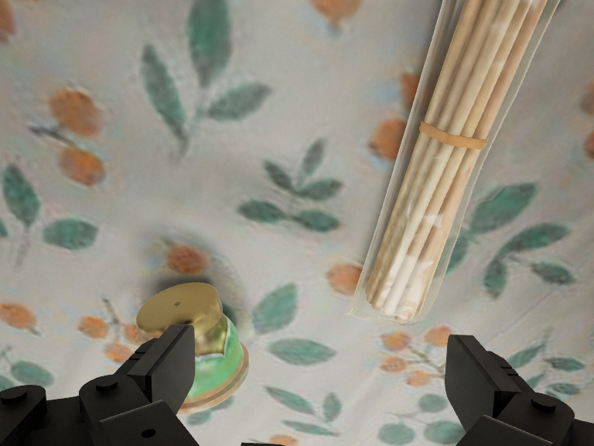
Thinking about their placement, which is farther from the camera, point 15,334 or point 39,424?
point 15,334

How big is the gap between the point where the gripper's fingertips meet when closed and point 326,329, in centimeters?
13.4

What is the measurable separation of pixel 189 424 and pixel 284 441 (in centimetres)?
7.9

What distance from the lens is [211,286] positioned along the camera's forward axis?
0.832 ft

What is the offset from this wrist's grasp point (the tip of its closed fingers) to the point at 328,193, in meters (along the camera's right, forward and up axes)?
(0.009, 0.077, 0.060)

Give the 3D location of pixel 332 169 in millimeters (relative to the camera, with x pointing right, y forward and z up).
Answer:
(19, 218, 27)

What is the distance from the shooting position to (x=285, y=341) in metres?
0.288

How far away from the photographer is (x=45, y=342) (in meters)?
0.303

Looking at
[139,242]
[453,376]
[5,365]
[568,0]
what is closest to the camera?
[453,376]

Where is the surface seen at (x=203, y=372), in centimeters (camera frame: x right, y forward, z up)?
(-5.1, 23.0, -8.1)

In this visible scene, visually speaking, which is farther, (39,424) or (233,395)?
(233,395)

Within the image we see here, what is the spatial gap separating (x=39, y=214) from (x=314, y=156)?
0.162 m

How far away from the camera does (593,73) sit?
18.7cm

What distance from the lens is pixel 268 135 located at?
0.689 feet

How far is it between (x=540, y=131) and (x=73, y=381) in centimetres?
35.4

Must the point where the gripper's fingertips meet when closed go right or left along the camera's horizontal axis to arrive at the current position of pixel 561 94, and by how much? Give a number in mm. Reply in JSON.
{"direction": "right", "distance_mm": 112}

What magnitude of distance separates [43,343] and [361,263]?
0.770ft

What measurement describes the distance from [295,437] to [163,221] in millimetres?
220

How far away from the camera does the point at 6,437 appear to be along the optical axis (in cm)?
8.2

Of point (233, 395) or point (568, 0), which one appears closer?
point (568, 0)

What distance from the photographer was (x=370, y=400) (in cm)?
31.8

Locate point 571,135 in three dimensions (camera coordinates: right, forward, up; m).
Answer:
(0.131, 0.202, 0.042)

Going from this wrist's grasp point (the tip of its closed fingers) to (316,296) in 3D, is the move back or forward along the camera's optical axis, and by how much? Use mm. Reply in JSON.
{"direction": "forward", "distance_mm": 116}

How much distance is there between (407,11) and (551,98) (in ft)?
0.258

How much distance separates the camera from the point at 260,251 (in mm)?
249

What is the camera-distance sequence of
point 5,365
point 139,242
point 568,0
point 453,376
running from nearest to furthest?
point 453,376 → point 568,0 → point 139,242 → point 5,365

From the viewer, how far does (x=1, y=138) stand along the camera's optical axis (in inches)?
8.61
